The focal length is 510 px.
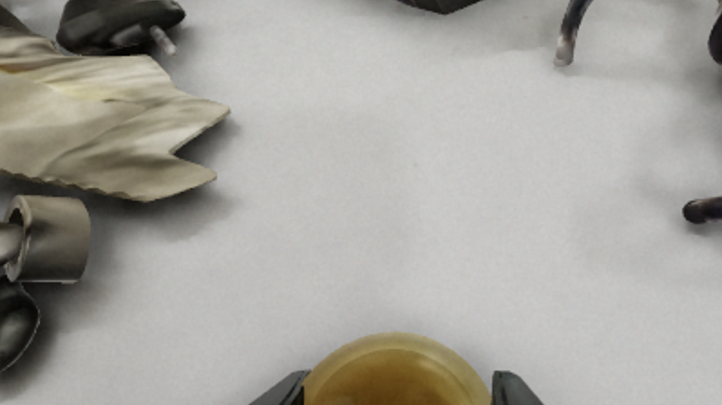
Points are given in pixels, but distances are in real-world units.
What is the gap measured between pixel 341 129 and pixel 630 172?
79 millimetres

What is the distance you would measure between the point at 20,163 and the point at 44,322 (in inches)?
1.38

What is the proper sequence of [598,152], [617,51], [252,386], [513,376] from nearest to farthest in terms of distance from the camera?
[513,376] < [252,386] < [598,152] < [617,51]

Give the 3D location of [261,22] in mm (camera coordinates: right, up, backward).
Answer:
(-33, 62, -178)

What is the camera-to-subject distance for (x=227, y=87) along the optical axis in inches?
6.19

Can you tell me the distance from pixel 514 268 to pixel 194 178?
0.248 feet

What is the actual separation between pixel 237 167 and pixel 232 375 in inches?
2.12

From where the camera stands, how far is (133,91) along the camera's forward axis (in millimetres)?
143

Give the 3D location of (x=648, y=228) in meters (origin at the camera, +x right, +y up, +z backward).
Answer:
(0.069, -0.006, -0.113)

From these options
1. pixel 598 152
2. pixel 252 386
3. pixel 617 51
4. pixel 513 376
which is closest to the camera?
pixel 513 376

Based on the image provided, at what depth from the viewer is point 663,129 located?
131mm

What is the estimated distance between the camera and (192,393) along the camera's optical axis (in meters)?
0.103

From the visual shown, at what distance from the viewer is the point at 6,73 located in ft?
0.474

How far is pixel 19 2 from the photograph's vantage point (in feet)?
0.639

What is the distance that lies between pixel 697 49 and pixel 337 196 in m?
0.129

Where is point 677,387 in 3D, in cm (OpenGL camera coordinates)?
(6.1, -3.6, -9.2)

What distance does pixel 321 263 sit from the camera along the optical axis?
0.117 metres

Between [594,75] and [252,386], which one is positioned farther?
[594,75]

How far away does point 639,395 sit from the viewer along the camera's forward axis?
0.092 meters

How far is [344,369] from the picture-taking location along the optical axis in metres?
0.082

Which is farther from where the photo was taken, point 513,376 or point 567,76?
point 567,76

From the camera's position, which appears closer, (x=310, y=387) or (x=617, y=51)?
(x=310, y=387)

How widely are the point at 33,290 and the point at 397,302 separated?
7.7 centimetres
